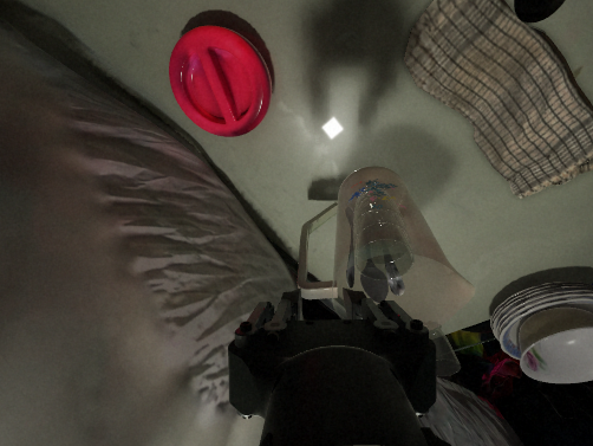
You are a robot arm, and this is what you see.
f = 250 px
**Question:** What is the depth value of the beige checked cloth at pixel [523, 107]? Use a full sentence.
**Answer:** The camera sees the beige checked cloth at pixel [523, 107] at a depth of 332 millimetres.

**Question:** How far off is the beige checked cloth at pixel [523, 107] from the plastic jug at pixel [369, 213]? Use a full sentence.
**Answer:** The plastic jug at pixel [369, 213] and the beige checked cloth at pixel [523, 107] are 281 millimetres apart.

**Question:** What depth would a depth sensor at the camera report for the surface at [415, 46]? Use a full sentence.
**Answer:** The estimated depth of the surface at [415, 46] from the camera is 315 millimetres.

